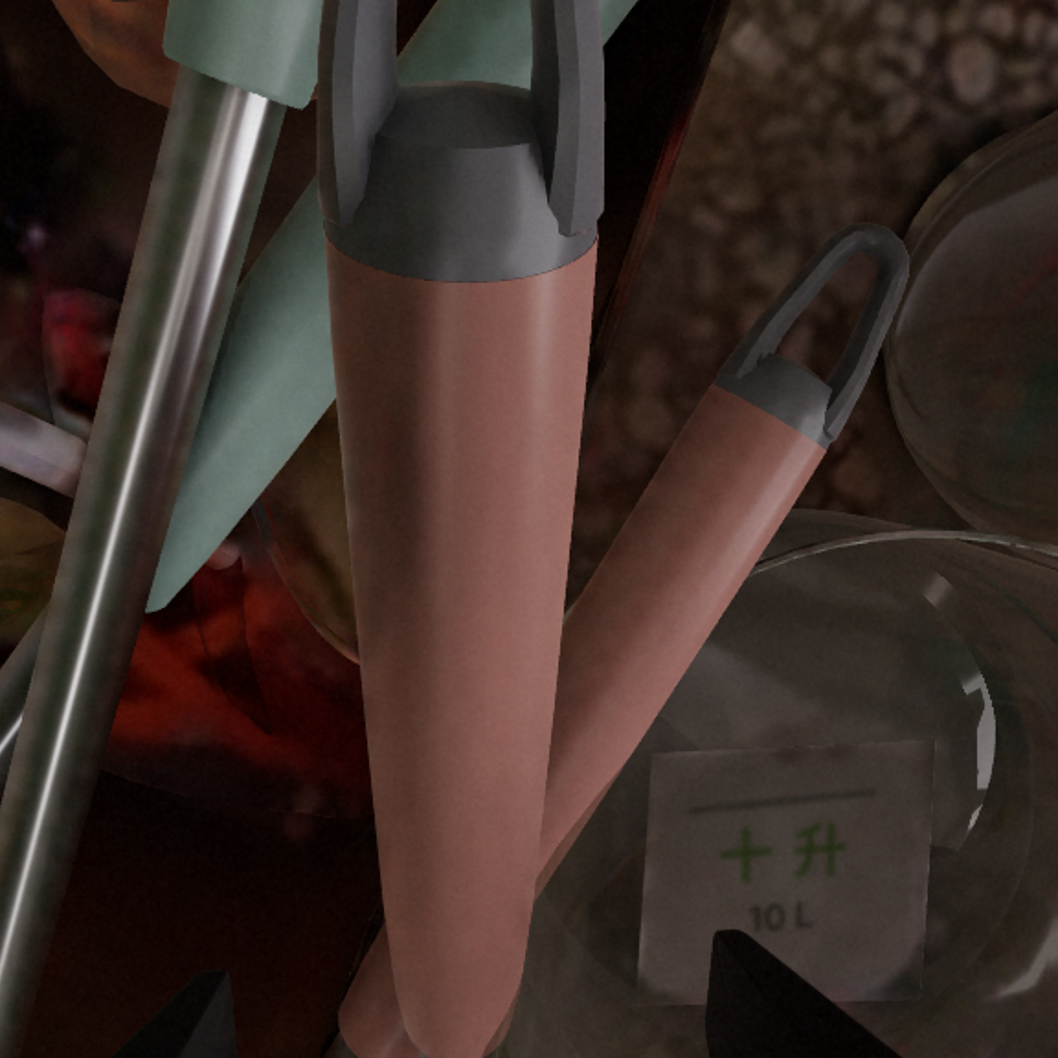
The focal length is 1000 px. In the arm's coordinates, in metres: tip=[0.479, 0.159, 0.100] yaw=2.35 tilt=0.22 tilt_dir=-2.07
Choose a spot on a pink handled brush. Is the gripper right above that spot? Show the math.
Pink handled brush: at (460, 728)
Spot straight below the gripper: (484, 861)
Gap right in the picture ≈ -0.002 m
Gap up in the picture ≈ 0.025 m
Picture right, in the arm's axes = (cos(yaw), sin(yaw)) = (cos(2.35), sin(2.35)) = (-0.703, 0.711)
Picture up, in the arm's axes = (-sin(yaw), cos(yaw)) = (-0.711, -0.703)
Move = gap right × picture right + gap up × picture up = -0.002 × (-0.703, 0.711) + 0.025 × (-0.711, -0.703) = (-0.016, -0.019) m
Target = tip + move = (0.479, 0.159) + (-0.016, -0.019) = (0.463, 0.140) m
Distance to move = √((-0.016)² + (-0.019)²) = 0.025 m
Lined up (within 0.02 m)? 0.025 ≥ 0.02, so no
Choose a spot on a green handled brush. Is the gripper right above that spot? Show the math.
Green handled brush: at (164, 382)
Spot straight below the gripper: (484, 861)
Gap right in the picture ≈ -0.051 m
Gap up in the picture ≈ 0.067 m
Picture right, in the arm's axes = (cos(yaw), sin(yaw)) = (cos(2.35), sin(2.35)) = (-0.703, 0.711)
Picture up, in the arm's axes = (-sin(yaw), cos(yaw)) = (-0.711, -0.703)
Move = gap right × picture right + gap up × picture up = -0.051 × (-0.703, 0.711) + 0.067 × (-0.711, -0.703) = (-0.012, -0.083) m
Target = tip + move = (0.479, 0.159) + (-0.012, -0.083) = (0.467, 0.076) m
Distance to move = √((-0.012)² + (-0.083)²) = 0.084 m
Lined up (within 0.02 m)? 0.084 ≥ 0.02, so no
